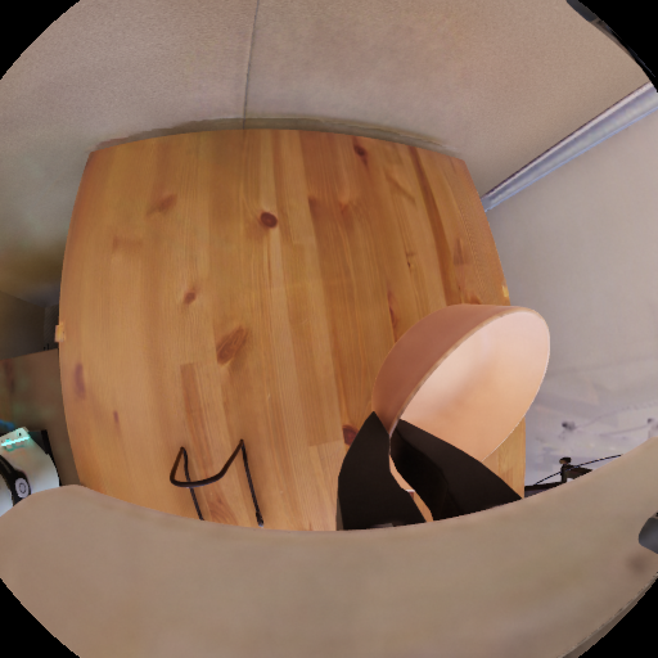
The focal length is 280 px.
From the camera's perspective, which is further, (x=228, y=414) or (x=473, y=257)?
(x=473, y=257)

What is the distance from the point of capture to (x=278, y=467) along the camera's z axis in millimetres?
316

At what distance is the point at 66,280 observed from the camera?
0.267 metres

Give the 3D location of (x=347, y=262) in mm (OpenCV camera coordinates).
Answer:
(26, -91, 382)

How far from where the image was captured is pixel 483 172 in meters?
0.606

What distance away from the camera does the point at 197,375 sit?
30.7 centimetres

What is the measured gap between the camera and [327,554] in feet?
0.121

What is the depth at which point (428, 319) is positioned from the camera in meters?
0.142

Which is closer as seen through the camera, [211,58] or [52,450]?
[211,58]

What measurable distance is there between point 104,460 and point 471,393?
414mm

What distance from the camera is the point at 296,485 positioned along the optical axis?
318 millimetres

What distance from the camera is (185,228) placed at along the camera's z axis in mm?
327

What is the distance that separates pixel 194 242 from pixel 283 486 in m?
0.330

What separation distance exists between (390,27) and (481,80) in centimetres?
19.8

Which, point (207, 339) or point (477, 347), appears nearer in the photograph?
point (477, 347)

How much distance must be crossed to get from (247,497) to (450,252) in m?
0.478

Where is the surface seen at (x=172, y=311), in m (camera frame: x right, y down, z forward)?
(-0.190, -0.021, 0.309)
